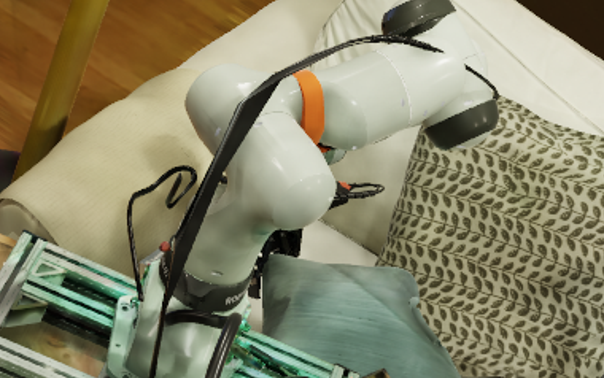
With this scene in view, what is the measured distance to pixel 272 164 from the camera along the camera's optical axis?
9.403ft

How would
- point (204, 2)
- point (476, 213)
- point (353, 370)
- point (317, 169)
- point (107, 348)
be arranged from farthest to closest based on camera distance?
point (204, 2) > point (476, 213) > point (353, 370) > point (107, 348) > point (317, 169)

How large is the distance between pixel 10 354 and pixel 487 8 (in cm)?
121.1

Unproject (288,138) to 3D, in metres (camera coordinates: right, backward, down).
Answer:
(-0.017, -2.886, -0.062)

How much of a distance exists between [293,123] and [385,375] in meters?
0.423

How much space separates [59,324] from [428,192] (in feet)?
2.516

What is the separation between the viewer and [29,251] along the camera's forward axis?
10.538ft

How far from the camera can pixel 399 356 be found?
341.7 cm

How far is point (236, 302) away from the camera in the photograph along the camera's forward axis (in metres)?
3.049

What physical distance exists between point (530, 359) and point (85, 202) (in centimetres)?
75.2

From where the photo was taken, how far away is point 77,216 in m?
3.480

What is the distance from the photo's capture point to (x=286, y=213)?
286.6cm

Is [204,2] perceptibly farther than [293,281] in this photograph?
Yes

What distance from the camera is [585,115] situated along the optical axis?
150.36 inches

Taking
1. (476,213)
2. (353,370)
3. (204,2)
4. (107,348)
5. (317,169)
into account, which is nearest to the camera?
(317,169)

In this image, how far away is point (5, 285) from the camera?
3.144 m

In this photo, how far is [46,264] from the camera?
318.7 cm

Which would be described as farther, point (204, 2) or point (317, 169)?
point (204, 2)

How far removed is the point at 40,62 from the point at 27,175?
1329 mm

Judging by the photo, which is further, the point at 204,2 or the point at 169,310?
the point at 204,2

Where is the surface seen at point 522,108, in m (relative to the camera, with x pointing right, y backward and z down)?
(0.350, -3.711, -0.127)

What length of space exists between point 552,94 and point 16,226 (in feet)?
3.063

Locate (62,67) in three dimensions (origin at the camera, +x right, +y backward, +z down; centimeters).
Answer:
(-42.6, -417.2, -21.7)
